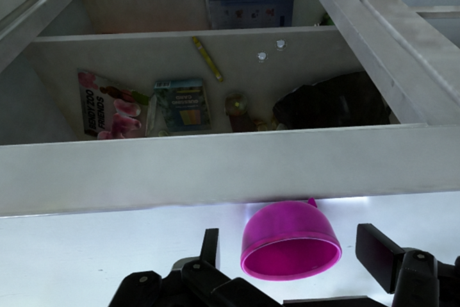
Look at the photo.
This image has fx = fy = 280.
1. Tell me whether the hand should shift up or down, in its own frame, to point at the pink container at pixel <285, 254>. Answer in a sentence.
To aim directly at the pink container at pixel <285, 254>, the end effector must shift, in its own frame, down.
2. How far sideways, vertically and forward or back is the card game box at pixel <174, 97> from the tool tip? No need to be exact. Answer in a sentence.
Measured from the fingertips in the gripper frame, the card game box at pixel <174, 97> lies 0.14 m left, 0.10 m up and 0.39 m forward.
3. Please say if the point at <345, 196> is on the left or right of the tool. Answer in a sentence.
To reach the point at <345, 196>, the hand has to go right.
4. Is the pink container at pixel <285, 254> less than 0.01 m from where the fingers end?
no
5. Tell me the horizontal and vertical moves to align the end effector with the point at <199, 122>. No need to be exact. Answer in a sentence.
Lining the jaws up with the point at <199, 122> requires a translation of 0.09 m left and 0.05 m up.
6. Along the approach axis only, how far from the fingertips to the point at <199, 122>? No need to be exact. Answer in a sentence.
Along the gripper's pointing direction, the point at <199, 122> lies ahead of the fingertips by 0.42 m.
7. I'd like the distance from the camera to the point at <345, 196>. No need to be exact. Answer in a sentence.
The picture puts the point at <345, 196> at a depth of 0.18 m.
